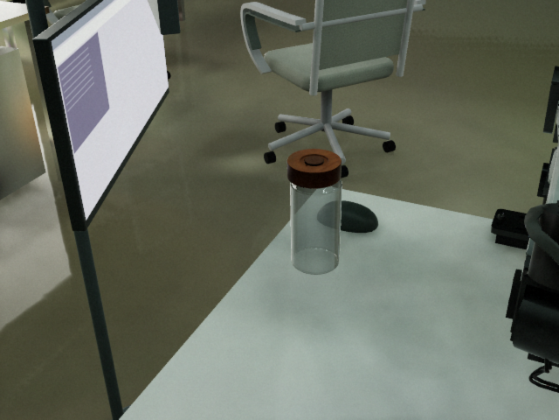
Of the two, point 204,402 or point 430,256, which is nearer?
point 204,402

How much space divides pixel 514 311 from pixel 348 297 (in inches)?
15.16

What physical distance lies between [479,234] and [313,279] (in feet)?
1.018

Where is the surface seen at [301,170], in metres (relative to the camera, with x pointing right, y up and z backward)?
(0.031, 0.056, -0.927)

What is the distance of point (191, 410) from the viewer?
782 mm

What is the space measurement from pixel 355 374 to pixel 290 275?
227mm

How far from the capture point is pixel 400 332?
89.5 centimetres

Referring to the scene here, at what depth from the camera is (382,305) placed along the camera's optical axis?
0.945 meters

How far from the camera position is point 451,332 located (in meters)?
0.894

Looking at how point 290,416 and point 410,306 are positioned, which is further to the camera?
point 410,306

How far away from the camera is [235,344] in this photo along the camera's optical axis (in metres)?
0.881

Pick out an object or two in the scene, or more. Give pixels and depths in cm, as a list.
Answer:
- brown wooden jar lid [300, 167]: 93.4 cm
- clear glass jar [307, 203]: 94.7 cm

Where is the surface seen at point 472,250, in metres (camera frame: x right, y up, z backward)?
(0.313, -0.066, -1.062)

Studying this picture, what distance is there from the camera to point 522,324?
1.760 feet

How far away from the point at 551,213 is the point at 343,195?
721mm

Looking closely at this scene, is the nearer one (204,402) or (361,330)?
(204,402)

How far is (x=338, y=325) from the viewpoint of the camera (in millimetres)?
909

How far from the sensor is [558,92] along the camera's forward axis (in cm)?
68.4
